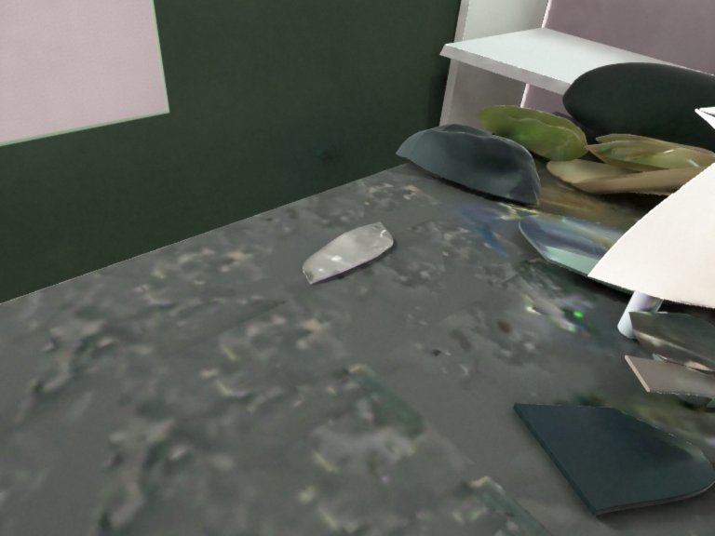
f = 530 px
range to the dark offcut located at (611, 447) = 27 centimeters
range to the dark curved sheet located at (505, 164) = 48 centimeters
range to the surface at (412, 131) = 90 centimeters
